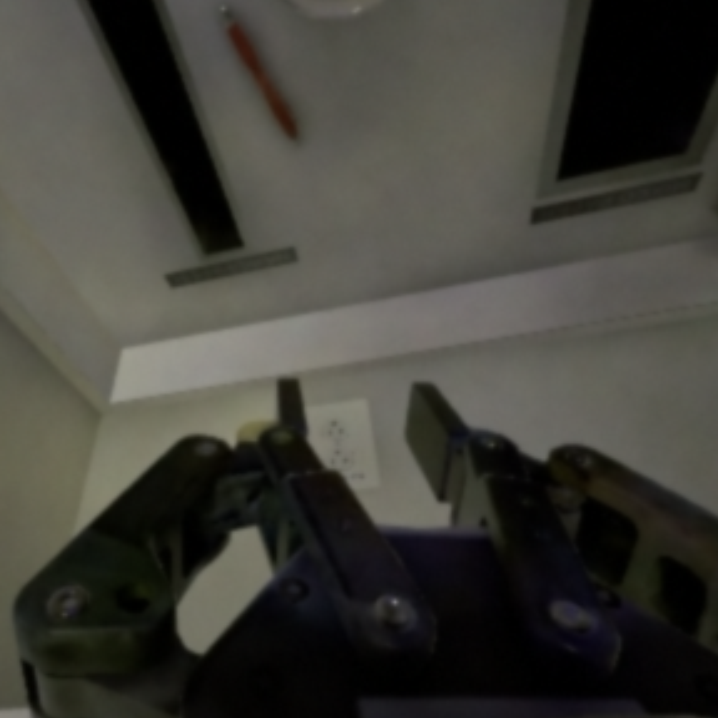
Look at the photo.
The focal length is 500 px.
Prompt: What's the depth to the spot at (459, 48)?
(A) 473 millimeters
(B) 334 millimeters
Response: (A)

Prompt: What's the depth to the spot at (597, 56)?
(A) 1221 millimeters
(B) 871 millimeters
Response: (B)

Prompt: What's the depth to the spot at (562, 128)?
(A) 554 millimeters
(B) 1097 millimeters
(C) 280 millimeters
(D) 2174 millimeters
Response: (A)

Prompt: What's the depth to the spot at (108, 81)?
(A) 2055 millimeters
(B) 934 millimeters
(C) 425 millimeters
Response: (C)

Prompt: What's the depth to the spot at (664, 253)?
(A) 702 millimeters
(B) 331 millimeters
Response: (A)

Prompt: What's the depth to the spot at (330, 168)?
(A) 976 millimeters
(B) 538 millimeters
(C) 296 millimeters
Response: (B)

